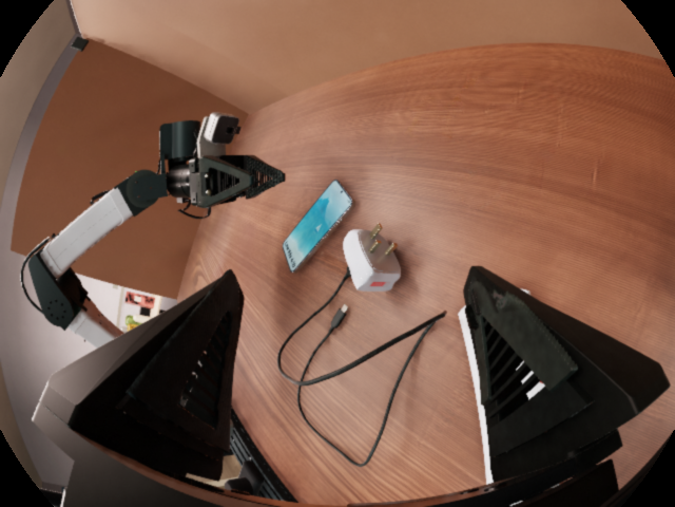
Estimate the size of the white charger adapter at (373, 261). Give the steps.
Actual span ≈ 6.7 cm
Edge pixels: (365, 230), (381, 291)
Span in the image = √((381 − 365)² + (291 − 230)²) = 63 px
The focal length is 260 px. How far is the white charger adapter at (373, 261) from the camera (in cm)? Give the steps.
Distance from the camera = focal length × actual span ÷ span in the image = 260 × 6.7 ÷ 63 = 27.7 cm
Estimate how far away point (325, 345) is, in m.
0.324
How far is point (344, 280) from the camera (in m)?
0.327
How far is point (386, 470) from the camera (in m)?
0.214
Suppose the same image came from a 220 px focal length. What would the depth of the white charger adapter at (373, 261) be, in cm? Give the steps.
Distance from the camera = focal length × actual span ÷ span in the image = 220 × 6.7 ÷ 63 = 23.4 cm
